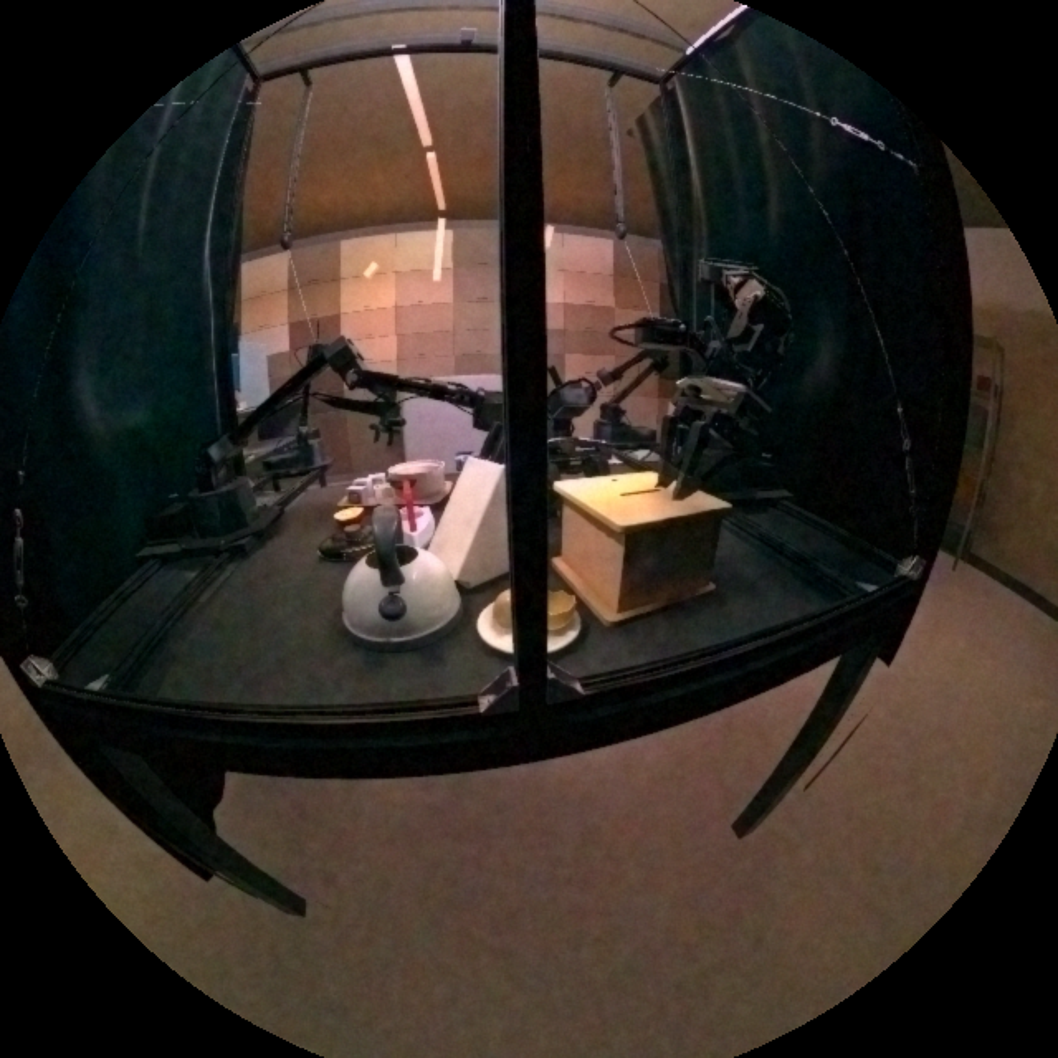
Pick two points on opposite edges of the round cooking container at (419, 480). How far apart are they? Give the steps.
Physical size ≈ 10.9 cm
Edge pixels: (388, 480), (444, 480)
Apparent size = 444 − 388 = 56 px
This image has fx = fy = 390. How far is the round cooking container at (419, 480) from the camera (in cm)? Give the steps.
Depth = focal length × physical size / apparent size = 390 × 10.9 / 56 = 75.9 cm
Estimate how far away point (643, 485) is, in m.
0.443
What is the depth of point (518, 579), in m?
0.218
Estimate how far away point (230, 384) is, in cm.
71.6
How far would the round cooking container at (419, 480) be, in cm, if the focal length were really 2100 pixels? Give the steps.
Depth = focal length × physical size / apparent size = 2100 × 10.9 / 56 = 408.8 cm
